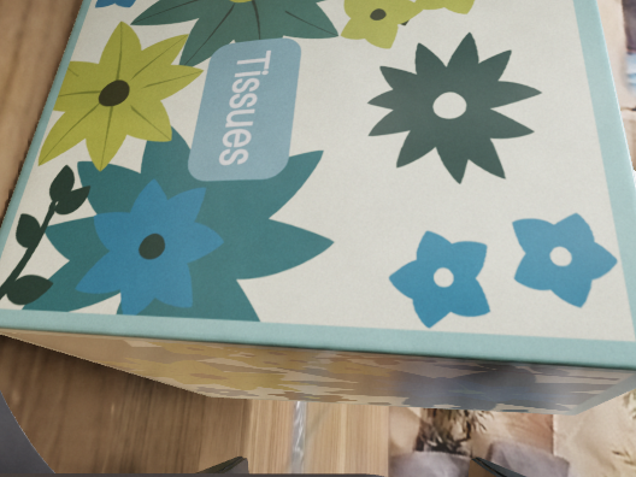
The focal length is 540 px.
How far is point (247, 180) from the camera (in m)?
0.111
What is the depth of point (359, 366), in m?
0.107
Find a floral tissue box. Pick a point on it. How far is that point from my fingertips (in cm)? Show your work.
Where the fingertips would meet: at (359, 471), depth ≈ 14.8 cm
Floral tissue box: at (429, 65), depth ≈ 11.6 cm
Ahead = object depth - fingertip depth = 11.6 - 14.8 = -3.2 cm
Right of the fingertips ≈ 1.6 cm
Down from the fingertips ≈ -10.4 cm
Distance = sqrt(ahead^2 + right^2 + down^2) = sqrt((-3.2)^2 + 1.6^2 + (-10.4)^2) = 11.0 cm
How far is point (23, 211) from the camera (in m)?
0.120
